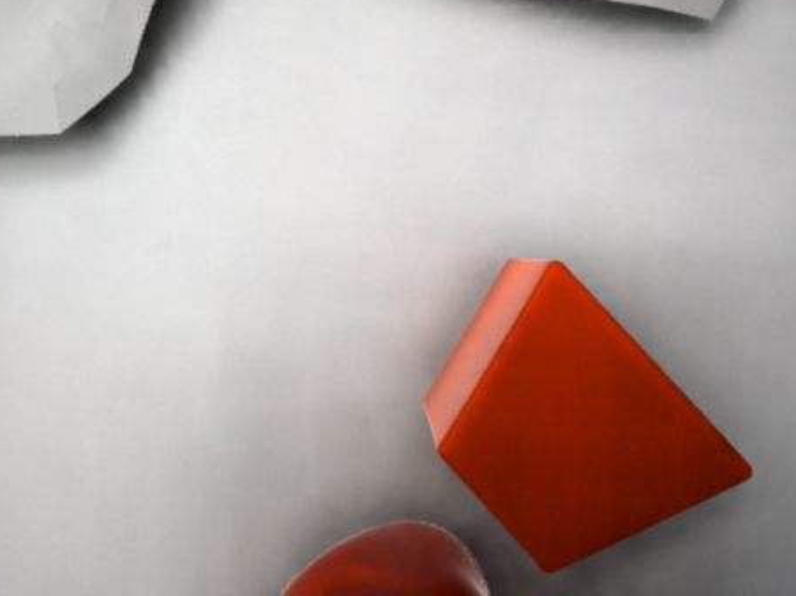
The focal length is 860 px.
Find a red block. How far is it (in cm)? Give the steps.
Position in the image: (565, 429)
Endpoints: (483, 504), (647, 352)
Apparent size = sqrt((647 - 483)**2 + (504 - 352)**2) = 224 px
Physical size ~ 3.1 cm
Depth = focal length * physical size / apparent size = 860 * 3.1 / 224 = 11.9 cm
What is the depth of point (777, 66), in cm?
15.8
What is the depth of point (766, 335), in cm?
15.9
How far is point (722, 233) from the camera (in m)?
0.159
